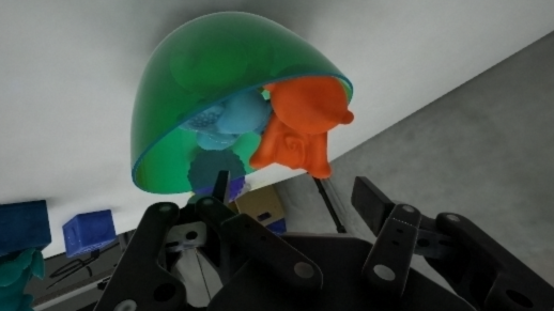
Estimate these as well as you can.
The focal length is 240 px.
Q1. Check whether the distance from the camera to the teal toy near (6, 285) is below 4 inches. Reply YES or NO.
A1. NO

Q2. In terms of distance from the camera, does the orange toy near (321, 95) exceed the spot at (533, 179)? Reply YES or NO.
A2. NO

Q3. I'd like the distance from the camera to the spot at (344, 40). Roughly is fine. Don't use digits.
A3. Ten inches

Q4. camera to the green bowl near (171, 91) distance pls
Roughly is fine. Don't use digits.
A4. Four inches

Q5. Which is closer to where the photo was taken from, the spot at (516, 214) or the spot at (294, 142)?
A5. The spot at (294, 142)

